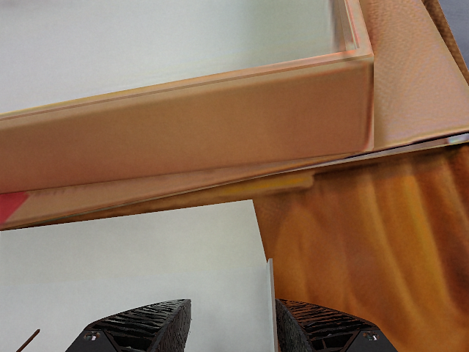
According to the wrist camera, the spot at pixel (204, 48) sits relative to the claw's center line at 14.8 cm up.
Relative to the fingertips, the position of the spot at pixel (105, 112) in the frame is higher.
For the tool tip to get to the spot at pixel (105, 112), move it 6.3 cm to the left, 9.1 cm up and 1.6 cm forward.
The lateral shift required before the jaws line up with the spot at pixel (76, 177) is 9.8 cm to the left.
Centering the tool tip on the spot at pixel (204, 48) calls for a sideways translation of 2.1 cm to the left.
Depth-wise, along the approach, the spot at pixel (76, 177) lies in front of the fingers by 6.3 cm.
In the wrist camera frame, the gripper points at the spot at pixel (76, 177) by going up.
